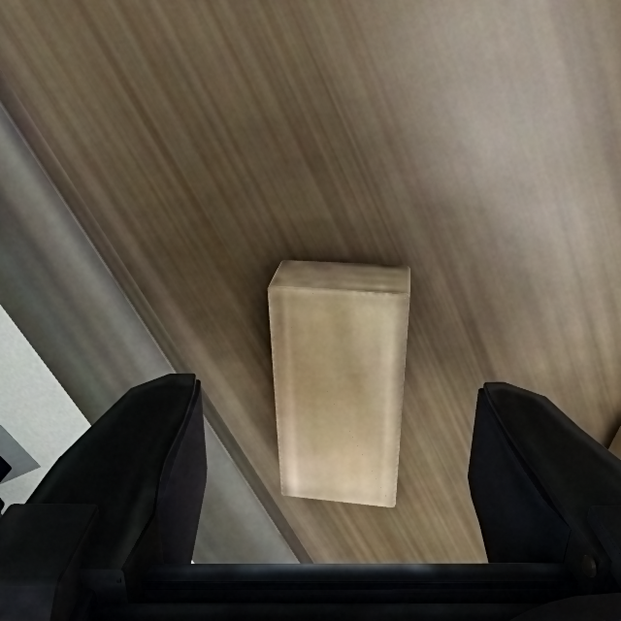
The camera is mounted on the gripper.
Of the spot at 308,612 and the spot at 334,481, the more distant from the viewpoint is the spot at 334,481.
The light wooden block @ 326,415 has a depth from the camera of 0.13 m.
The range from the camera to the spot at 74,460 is 0.08 m.
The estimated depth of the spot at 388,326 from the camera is 0.11 m.
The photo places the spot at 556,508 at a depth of 0.07 m.
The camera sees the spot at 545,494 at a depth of 0.08 m.
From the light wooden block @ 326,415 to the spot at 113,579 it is 0.07 m.
